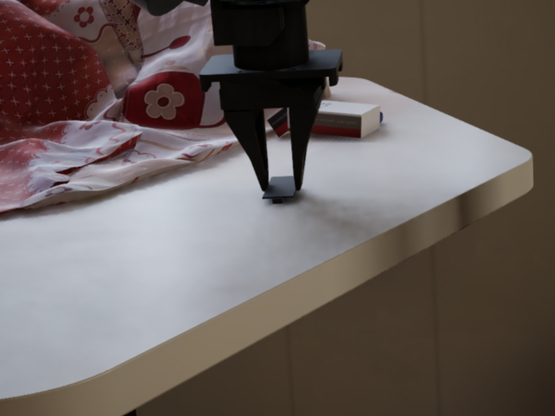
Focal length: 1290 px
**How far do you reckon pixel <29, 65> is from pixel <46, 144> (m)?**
0.21 meters

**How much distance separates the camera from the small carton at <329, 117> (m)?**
1.22 meters

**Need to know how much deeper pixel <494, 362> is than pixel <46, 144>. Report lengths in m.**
1.05 meters

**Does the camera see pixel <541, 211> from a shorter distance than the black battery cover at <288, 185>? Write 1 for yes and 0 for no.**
0

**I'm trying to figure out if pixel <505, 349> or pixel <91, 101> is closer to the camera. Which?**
Pixel <91, 101>

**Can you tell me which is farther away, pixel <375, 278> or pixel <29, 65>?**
Pixel <375, 278>

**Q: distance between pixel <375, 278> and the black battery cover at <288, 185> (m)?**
1.17 meters

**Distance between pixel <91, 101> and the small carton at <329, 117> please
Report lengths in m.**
0.28 meters

